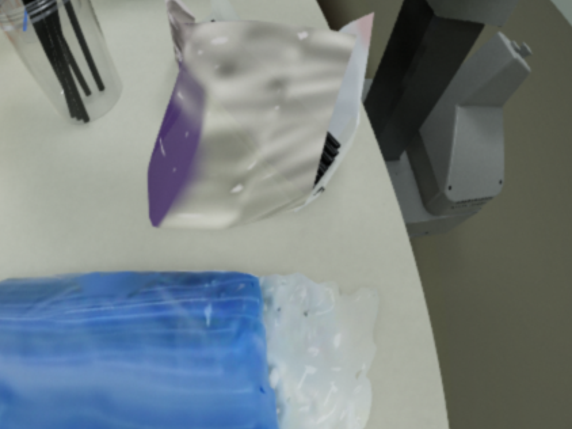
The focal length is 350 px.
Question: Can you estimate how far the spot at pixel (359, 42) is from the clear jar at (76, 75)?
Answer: 279 mm

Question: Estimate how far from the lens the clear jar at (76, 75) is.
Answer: 289 mm

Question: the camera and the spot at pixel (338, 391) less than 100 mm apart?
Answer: No

